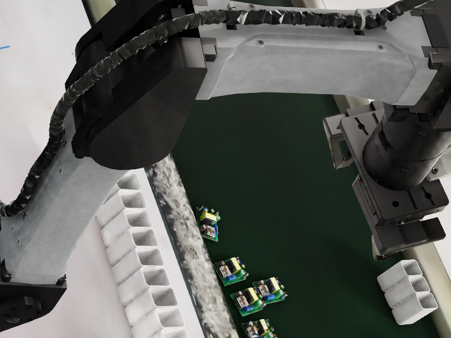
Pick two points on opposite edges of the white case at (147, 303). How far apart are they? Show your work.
Actual size: about 5.9 cm
Opposite edges: (126, 313), (174, 292)
Apparent size = sqrt((174 - 126)^2 + (313 - 292)^2) = 52 px
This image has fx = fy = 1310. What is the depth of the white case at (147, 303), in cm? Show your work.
Depth = focal length * actual size / apparent size = 1310 * 5.9 / 52 = 148.6 cm
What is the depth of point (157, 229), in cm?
156.0
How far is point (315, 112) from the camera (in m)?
1.931
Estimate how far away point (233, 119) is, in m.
1.802
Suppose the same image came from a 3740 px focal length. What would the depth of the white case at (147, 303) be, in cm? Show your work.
Depth = focal length * actual size / apparent size = 3740 * 5.9 / 52 = 424.3 cm
